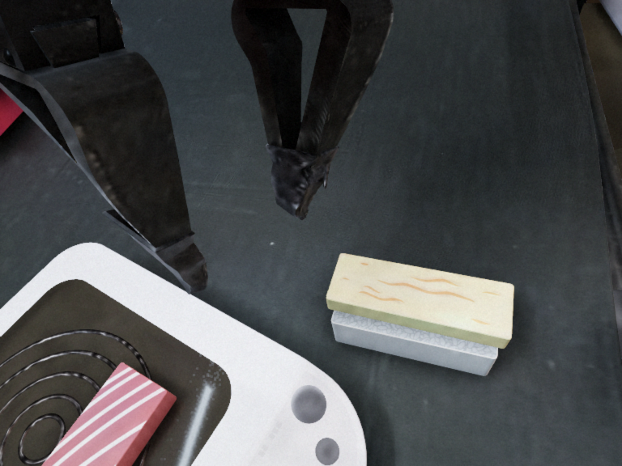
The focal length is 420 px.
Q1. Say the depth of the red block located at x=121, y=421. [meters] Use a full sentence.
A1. From the lens, the red block located at x=121, y=421 is about 0.150 metres away.

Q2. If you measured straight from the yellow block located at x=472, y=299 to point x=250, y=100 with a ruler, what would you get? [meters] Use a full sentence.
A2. The yellow block located at x=472, y=299 and point x=250, y=100 are 0.239 metres apart.

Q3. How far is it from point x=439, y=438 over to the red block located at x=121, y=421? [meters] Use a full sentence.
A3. The red block located at x=121, y=421 lies at a distance from point x=439, y=438 of about 0.124 metres.

